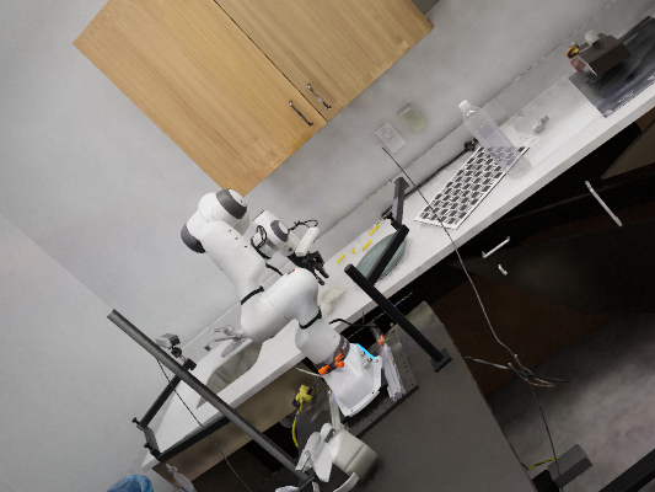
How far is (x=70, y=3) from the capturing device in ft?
8.319

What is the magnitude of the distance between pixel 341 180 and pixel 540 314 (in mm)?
964

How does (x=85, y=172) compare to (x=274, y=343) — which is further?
(x=85, y=172)

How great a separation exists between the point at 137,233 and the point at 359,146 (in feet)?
3.464

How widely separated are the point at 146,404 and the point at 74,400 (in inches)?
12.76

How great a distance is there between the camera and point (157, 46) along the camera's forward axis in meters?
2.220

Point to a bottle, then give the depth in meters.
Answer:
(495, 145), 2.051 meters

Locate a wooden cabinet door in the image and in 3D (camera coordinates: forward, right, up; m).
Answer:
(257, 132), at (2.319, -0.240, 0.389)

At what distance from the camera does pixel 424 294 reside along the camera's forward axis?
7.342ft

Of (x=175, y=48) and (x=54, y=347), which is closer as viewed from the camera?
(x=175, y=48)

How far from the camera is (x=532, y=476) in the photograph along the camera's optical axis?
2.385 metres

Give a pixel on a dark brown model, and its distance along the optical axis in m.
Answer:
(600, 55), 1.965 m

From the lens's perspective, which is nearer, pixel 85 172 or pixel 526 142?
pixel 526 142

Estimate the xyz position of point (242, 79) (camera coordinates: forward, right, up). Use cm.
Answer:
(224.0, -28.0, 55.1)

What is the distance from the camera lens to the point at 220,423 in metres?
1.850

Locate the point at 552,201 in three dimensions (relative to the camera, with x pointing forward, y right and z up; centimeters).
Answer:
(204.0, 68.0, 13.6)

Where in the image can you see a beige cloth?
(334, 293)

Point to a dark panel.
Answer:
(629, 80)

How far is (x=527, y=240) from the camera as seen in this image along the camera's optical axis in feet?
8.410

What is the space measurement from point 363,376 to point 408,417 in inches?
7.53

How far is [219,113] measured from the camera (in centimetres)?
230.4

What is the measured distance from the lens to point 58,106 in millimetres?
2730
